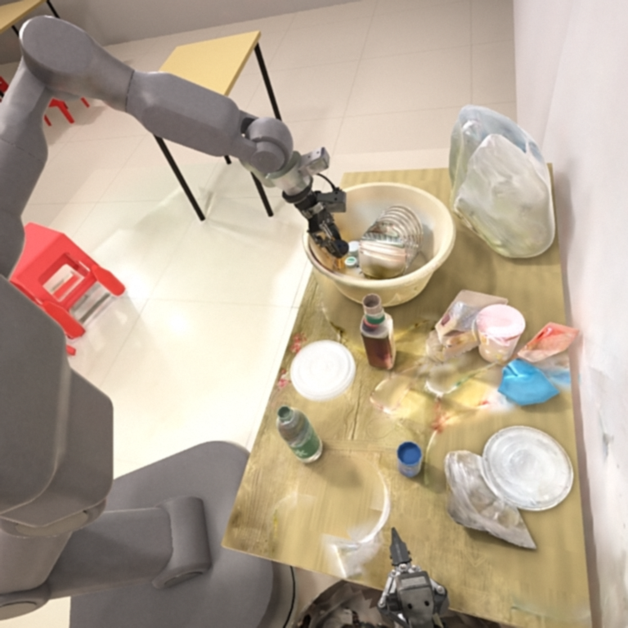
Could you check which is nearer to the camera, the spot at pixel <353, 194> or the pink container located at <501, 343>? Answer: The pink container located at <501, 343>
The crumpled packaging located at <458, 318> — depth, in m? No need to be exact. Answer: About 0.90 m
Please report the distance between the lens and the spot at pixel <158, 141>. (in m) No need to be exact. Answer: About 2.15 m
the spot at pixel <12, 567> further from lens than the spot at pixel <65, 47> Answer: Yes
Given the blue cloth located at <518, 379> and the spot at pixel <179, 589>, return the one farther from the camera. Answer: The spot at pixel <179, 589>
